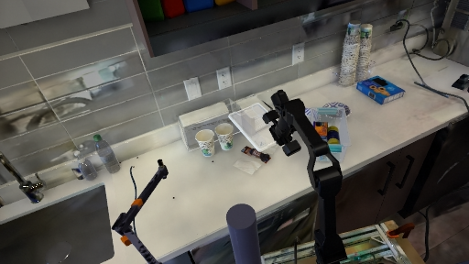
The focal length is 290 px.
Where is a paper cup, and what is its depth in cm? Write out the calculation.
Position in the image: (223, 132)
Opposite edges: (224, 122), (224, 150)
Size in the image = 150 - 122 = 28 px
Real size: about 13.3 cm
Distance from the camera = focal length * real size / size in the image = 290 * 13.3 / 28 = 137.8 cm
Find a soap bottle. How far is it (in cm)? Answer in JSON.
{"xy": [89, 174], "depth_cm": 135.2}
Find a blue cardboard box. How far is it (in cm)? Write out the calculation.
Position in the image: (376, 89)
Opposite edges: (362, 80), (395, 99)
Size in the image = sqrt((395 - 362)^2 + (99 - 80)^2) = 38 px
Real size: about 20.7 cm
Distance from the camera = focal length * real size / size in the image = 290 * 20.7 / 38 = 158.0 cm
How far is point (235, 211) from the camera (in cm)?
34.5
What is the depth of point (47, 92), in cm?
114.8
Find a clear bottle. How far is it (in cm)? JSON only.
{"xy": [110, 158], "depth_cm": 133.9}
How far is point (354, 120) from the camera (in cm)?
150.6
